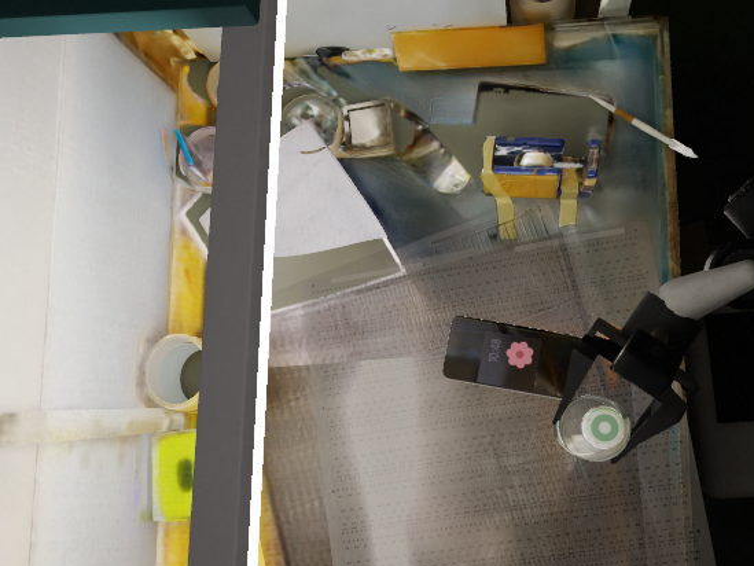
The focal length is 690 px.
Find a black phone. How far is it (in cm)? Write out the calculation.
Pixel: (506, 351)
Endpoints: (505, 389), (517, 325)
Size in the image = √((517 − 505)² + (389 − 325)²) = 65 px
Real size ≈ 7.6 cm
Distance from the camera = focal length × real size / size in the image = 690 × 7.6 / 65 = 80.7 cm
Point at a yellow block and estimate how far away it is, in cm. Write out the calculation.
Pixel: (429, 57)
Endpoints: (342, 55), (545, 44)
Size in the image = √((545 − 342)² + (55 − 44)²) = 203 px
Real size ≈ 25.8 cm
Distance from the camera = focal length × real size / size in the image = 690 × 25.8 / 203 = 87.7 cm
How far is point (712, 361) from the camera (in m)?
1.269
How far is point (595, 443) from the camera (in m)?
0.526
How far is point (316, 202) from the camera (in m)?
0.867
